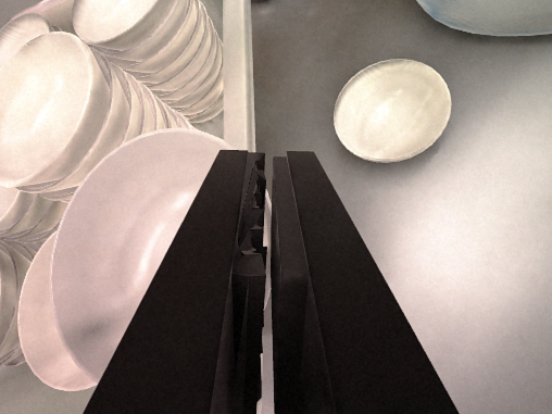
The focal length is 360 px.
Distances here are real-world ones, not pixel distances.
distance from the spot at pixel 127,298 to the spot at pixel 34,54 is roughly thirteen centimetres
As the crow flies, the spot at pixel 55,21 to the spot at pixel 261,10 is eighteen centimetres.
Taking the spot at pixel 127,298 as the reference, the spot at pixel 384,89 is farther away by fourteen centimetres.
The camera sees the spot at pixel 55,21 at a depth of twenty-nine centimetres.
In the comparison between the spot at pixel 34,54 and the spot at pixel 261,10, the closer to the camera is the spot at pixel 34,54.
